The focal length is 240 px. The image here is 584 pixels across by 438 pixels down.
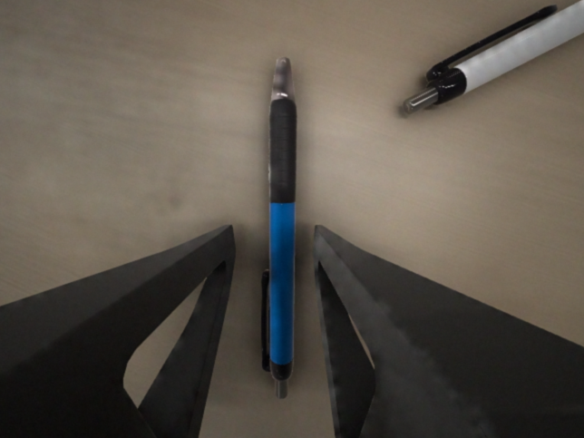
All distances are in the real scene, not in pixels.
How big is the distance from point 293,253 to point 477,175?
0.084 m

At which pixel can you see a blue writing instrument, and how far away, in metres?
[280,123], 0.086 metres

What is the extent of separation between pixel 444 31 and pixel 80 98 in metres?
0.148

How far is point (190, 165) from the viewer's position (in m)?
0.099

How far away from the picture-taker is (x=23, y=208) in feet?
0.334

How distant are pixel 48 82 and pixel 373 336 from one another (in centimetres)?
14.4

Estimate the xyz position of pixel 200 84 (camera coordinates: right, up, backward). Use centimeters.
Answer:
(-3.7, 5.4, -9.3)

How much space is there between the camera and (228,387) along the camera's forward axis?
118mm

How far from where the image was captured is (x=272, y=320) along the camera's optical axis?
0.102 metres

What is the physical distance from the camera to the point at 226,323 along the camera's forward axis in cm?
11.2

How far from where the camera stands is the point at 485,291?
0.361 feet

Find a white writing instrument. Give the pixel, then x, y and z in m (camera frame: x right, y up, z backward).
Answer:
[448, 88], at (0.056, 0.047, -0.084)

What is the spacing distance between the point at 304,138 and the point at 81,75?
0.306 ft

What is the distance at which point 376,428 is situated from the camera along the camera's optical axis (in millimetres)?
36

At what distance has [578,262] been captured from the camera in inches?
4.24

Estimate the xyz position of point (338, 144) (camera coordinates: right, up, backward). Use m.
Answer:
(0.019, 0.031, -0.098)
